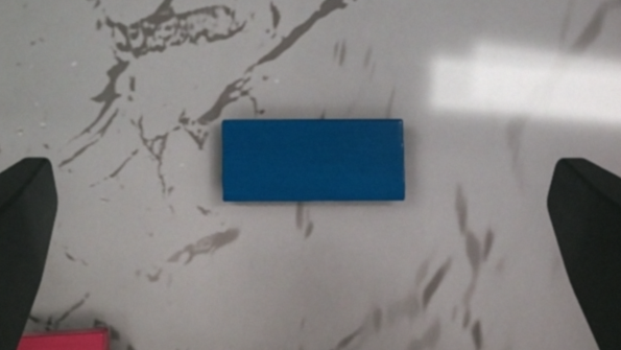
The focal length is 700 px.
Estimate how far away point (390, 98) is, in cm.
17.5
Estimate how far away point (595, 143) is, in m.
0.174
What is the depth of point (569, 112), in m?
0.174
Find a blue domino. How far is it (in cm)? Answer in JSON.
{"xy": [249, 155], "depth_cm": 16.7}
